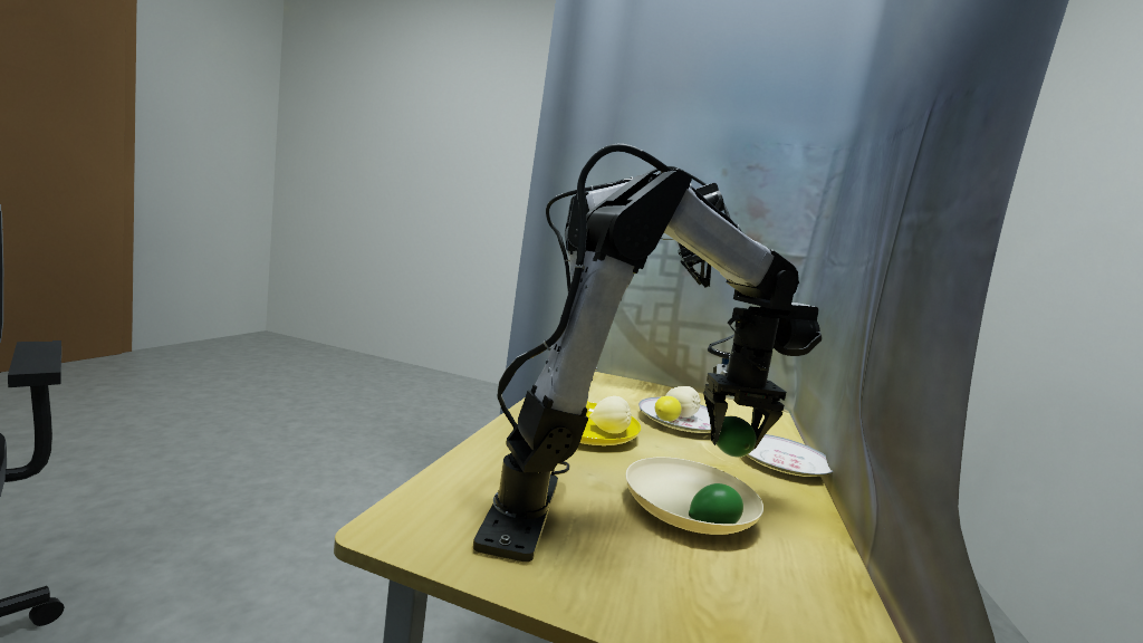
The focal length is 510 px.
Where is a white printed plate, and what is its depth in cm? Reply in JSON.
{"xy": [786, 453], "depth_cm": 100.2}
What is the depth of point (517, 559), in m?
0.555
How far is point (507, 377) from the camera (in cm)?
66.8
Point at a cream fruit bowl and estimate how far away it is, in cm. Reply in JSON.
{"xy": [660, 482], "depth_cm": 78.7}
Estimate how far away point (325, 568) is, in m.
1.559
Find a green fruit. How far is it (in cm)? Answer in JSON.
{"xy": [730, 443], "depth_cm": 74.4}
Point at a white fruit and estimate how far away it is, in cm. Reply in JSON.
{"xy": [608, 419], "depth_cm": 94.3}
